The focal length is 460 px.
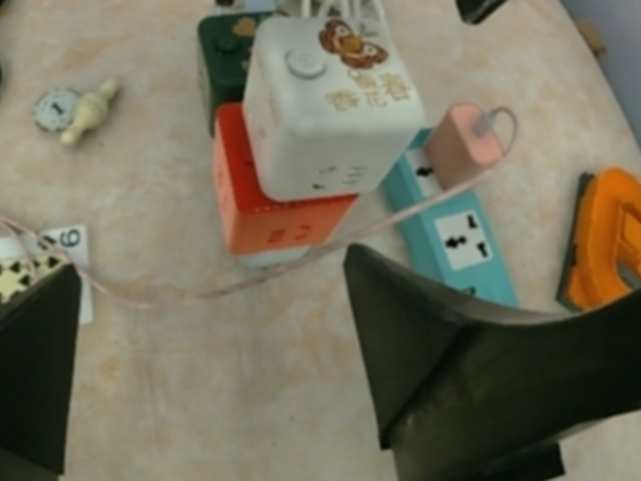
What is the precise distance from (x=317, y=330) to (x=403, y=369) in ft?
0.563

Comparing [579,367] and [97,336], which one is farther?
[97,336]

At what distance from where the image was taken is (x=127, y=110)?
0.986ft

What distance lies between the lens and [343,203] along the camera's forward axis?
0.707 ft

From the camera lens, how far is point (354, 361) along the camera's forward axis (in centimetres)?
27.6

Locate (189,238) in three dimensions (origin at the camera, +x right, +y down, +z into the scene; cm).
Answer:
(-8.1, -0.1, 27.9)

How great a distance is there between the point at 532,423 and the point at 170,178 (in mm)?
270

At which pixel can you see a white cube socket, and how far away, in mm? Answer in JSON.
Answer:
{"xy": [306, 78], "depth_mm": 159}

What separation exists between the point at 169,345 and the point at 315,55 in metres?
0.181

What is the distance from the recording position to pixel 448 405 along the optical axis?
9.2 centimetres

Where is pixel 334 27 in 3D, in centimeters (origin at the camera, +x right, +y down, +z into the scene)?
(0.9, -8.4, 17.1)

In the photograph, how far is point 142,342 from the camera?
0.821ft

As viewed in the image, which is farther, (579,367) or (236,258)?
(236,258)

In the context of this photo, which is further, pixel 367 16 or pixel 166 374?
pixel 367 16

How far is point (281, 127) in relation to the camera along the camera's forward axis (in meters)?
0.156

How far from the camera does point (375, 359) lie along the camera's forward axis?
0.130 m

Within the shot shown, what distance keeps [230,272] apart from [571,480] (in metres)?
0.294

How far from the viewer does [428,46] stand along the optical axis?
390 mm
